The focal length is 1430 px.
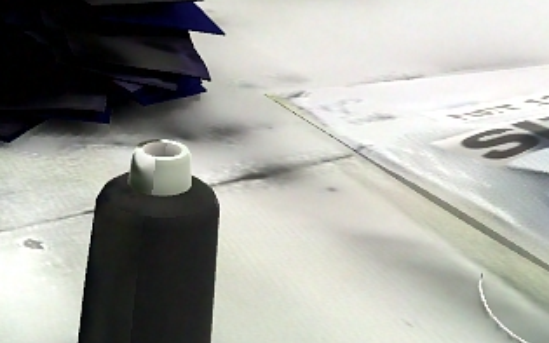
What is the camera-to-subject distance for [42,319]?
0.708 meters

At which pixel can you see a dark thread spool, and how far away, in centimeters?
(150, 296), 62.2 centimeters

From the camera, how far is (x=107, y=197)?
623 millimetres

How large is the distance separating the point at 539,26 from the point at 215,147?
428 mm

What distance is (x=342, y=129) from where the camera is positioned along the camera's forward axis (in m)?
0.972

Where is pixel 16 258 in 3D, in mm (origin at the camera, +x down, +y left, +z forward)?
(46, 138, 765)

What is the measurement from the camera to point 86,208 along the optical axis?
830 mm

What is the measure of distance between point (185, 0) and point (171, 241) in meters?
0.430

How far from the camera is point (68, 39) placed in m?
0.970

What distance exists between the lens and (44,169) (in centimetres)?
87.5

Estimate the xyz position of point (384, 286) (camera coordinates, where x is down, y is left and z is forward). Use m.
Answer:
(0.062, -0.059, 0.769)

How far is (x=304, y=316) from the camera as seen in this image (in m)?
0.732

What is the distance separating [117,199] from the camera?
61.9 cm
